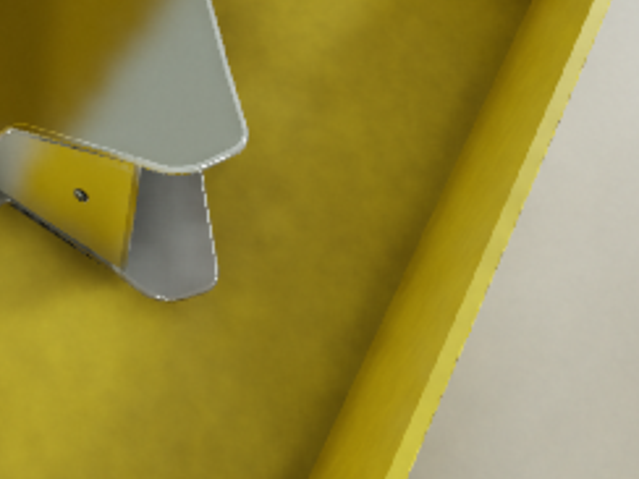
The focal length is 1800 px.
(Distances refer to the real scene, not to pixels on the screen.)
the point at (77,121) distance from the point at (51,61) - 1.8 cm
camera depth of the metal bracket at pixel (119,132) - 31.5 cm
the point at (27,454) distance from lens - 30.9 cm
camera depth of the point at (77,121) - 31.8 cm
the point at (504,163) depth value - 32.9 cm
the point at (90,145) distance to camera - 31.3 cm
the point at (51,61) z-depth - 33.0 cm
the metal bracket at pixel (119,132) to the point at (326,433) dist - 6.9 cm
